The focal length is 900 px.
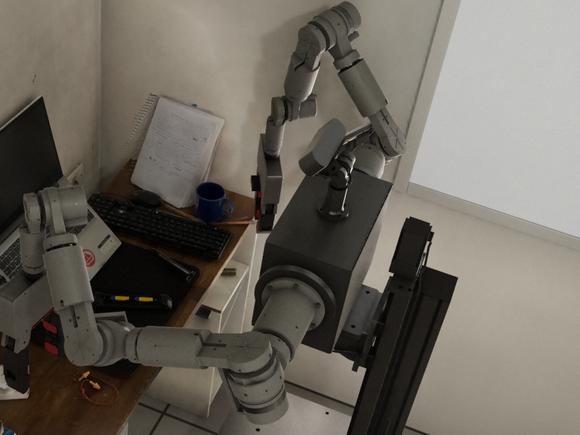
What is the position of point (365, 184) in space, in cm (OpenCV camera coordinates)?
(16.2, -7.1, 194.0)

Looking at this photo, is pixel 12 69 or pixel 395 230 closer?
pixel 12 69

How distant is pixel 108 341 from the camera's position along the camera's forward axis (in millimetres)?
1659

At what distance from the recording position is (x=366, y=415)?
2078 millimetres

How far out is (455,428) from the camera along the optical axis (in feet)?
9.935

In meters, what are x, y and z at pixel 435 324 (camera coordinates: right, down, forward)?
(0.306, 0.225, 1.885)

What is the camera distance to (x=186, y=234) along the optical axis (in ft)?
8.334

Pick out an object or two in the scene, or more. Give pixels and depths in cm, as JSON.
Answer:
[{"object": "large spiral notebook", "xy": [187, 143], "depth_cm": 263.4}, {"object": "black elongated casing", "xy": [161, 259], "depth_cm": 245.5}, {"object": "black keyboard", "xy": [176, 232], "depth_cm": 254.4}, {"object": "blue mug", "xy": [206, 206], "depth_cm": 258.0}]

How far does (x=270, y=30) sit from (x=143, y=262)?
2.348 ft

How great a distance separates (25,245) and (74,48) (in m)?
0.897

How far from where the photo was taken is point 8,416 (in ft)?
6.637

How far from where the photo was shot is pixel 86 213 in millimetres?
1700

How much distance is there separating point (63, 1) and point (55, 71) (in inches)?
7.36

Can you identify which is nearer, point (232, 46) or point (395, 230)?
point (232, 46)

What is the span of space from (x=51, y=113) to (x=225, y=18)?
0.537 m

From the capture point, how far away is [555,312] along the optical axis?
2.601m

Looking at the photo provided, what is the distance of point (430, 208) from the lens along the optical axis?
254.2 cm

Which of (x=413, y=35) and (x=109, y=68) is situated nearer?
(x=413, y=35)
